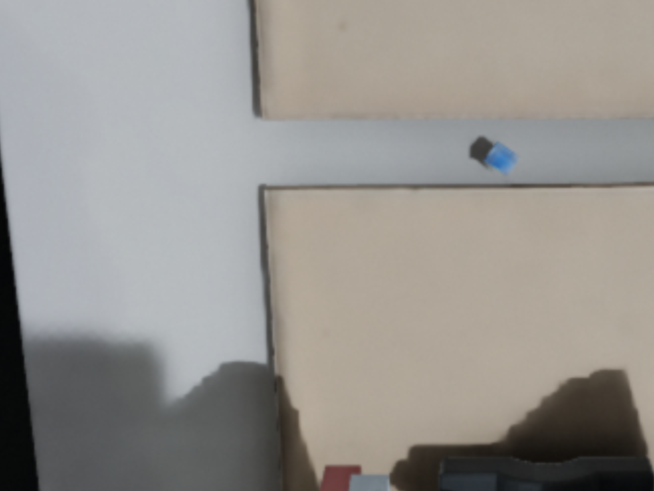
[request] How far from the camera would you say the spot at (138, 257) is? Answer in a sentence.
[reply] The spot at (138, 257) lies at roughly 15.8 centimeters from the camera.
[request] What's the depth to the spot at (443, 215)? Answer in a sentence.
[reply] The spot at (443, 215) lies at roughly 14.8 centimeters from the camera.
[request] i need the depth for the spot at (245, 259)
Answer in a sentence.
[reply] The spot at (245, 259) lies at roughly 15.6 centimeters from the camera.
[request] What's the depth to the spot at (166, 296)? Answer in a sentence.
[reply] The range from the camera to the spot at (166, 296) is 15.9 centimeters.
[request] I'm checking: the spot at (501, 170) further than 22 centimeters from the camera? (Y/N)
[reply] N
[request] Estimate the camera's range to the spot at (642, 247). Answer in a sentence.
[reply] Measured from the camera, the spot at (642, 247) is 14.5 centimeters away.
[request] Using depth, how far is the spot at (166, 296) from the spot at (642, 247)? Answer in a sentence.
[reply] The direct distance between the spot at (166, 296) and the spot at (642, 247) works out to 6.3 centimeters.
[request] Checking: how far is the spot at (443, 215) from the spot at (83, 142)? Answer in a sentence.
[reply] The direct distance between the spot at (443, 215) and the spot at (83, 142) works out to 4.7 centimeters.
